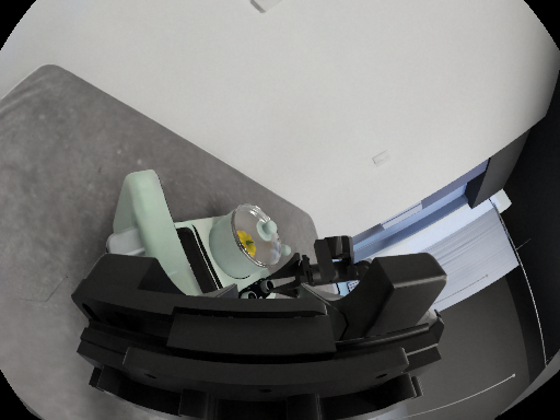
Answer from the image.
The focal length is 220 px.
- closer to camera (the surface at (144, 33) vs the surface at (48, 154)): The surface at (48, 154)
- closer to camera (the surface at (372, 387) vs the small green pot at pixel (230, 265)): The surface at (372, 387)
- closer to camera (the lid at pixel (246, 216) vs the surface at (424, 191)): The lid at pixel (246, 216)
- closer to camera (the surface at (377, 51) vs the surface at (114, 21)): The surface at (114, 21)
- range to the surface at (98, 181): 36 centimetres
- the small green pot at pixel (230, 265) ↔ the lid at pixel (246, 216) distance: 11 centimetres
